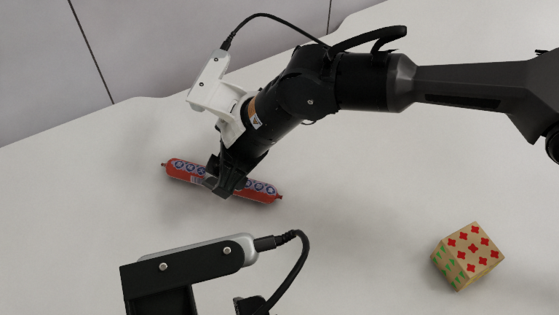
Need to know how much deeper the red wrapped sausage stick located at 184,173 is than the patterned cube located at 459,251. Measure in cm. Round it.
The gap is 9 centimetres.
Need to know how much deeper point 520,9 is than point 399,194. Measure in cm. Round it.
The gap is 20 centimetres.
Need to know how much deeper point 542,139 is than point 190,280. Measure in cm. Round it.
The gap is 43 centimetres.
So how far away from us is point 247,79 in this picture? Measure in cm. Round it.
About 84 centimetres.
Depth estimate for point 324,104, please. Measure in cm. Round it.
I'd say 50 centimetres.
